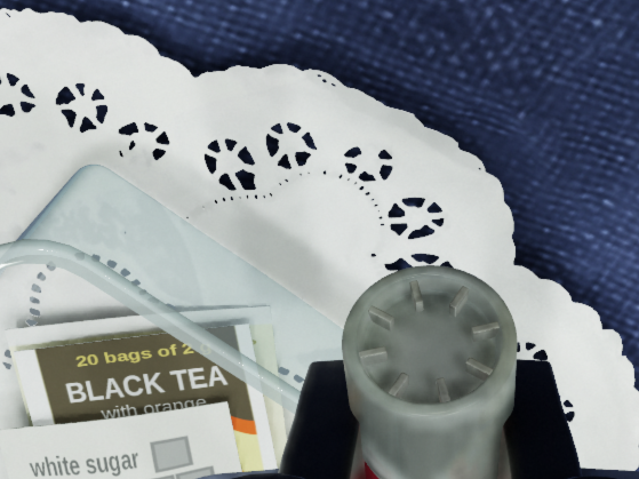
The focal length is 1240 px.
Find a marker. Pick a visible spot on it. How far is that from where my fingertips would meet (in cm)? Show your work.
Where the fingertips would meet: pixel (430, 438), depth ≈ 15.4 cm
Marker: pixel (421, 409), depth ≈ 12.3 cm
Forward = object depth - fingertip depth = 12.3 - 15.4 = -3.1 cm
Right of the fingertips ≈ -0.1 cm
Down from the fingertips ≈ -1.2 cm
Total distance = √(forward² + right² + down²) = √((-3.1)² + (-0.1)² + (-1.2)²) = 3.3 cm
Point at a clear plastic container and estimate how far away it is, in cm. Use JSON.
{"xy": [152, 263], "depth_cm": 26.1}
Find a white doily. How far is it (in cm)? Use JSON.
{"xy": [332, 250], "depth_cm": 29.4}
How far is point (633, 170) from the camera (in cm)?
29.7
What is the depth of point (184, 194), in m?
0.29
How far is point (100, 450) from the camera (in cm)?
30.3
